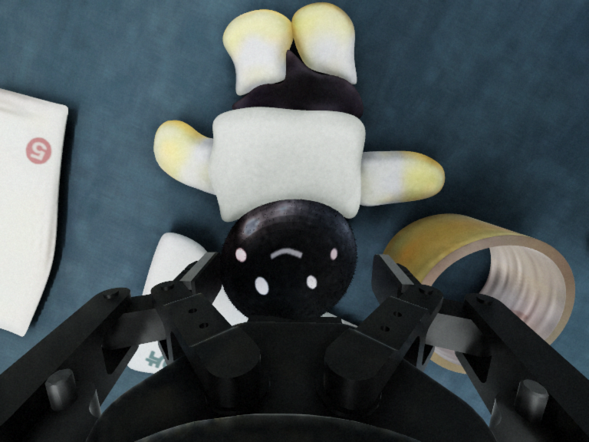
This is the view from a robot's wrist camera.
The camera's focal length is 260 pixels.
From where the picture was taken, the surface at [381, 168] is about 15.4 centimeters away.
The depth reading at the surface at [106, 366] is 9.0 centimeters.
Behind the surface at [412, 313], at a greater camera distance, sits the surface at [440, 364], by 7.5 centimeters.
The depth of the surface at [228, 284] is 13.4 centimeters.
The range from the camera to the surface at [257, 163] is 13.3 centimeters.
